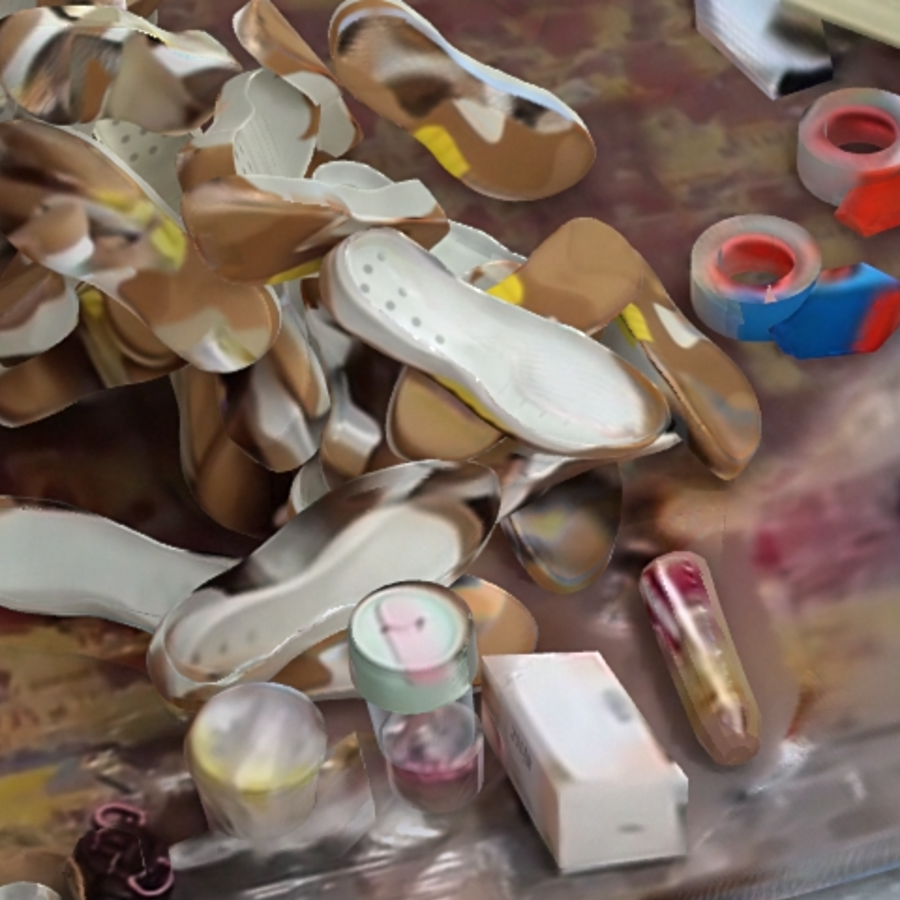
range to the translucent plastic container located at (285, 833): 3.1m.
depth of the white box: 3.1m.
